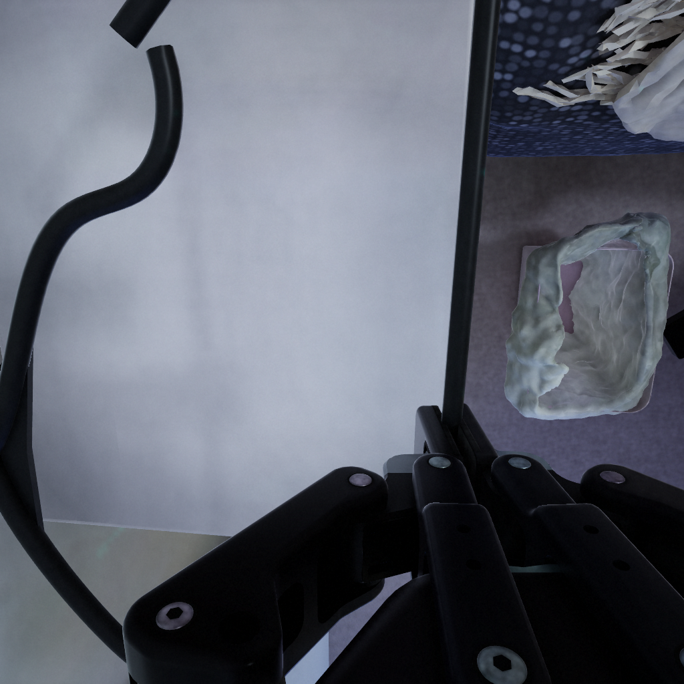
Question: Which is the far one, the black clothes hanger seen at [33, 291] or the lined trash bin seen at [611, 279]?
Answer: In this photo, of the black clothes hanger seen at [33, 291] and the lined trash bin seen at [611, 279], the more distant one is the lined trash bin.

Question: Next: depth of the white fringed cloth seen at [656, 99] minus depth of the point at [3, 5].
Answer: The depth offset of the white fringed cloth seen at [656, 99] relative to the point at [3, 5] is 2.8in.

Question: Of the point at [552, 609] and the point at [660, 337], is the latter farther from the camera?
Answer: yes

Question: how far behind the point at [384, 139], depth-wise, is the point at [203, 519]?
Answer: How much farther the point at [203, 519] is than the point at [384, 139] from the camera: 3.6in.

